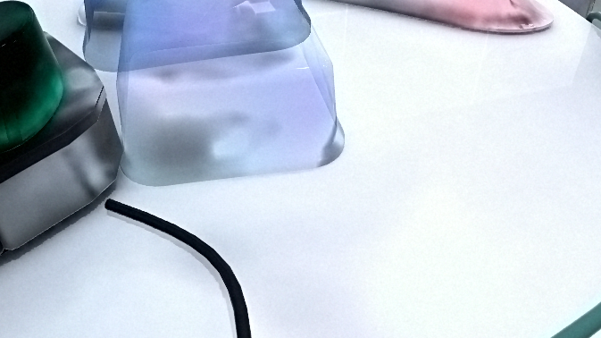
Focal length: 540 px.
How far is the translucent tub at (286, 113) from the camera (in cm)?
26.8
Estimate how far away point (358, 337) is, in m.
0.211
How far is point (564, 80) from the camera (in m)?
0.366
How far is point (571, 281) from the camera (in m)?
0.234
